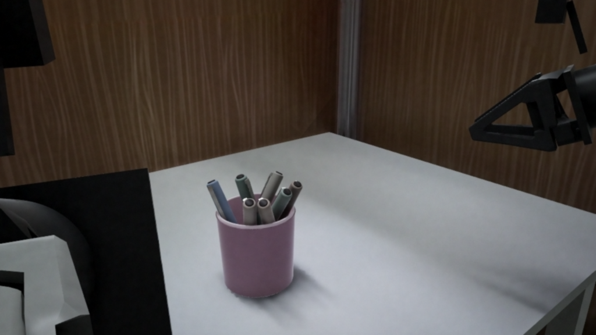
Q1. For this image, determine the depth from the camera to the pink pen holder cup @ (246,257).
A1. 0.487 m

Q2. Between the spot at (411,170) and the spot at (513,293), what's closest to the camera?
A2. The spot at (513,293)

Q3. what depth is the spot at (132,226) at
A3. 0.163 m

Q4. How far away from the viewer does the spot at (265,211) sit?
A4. 0.460 m

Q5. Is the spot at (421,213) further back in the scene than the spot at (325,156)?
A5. Nope

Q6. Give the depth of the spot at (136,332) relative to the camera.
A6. 0.160 m

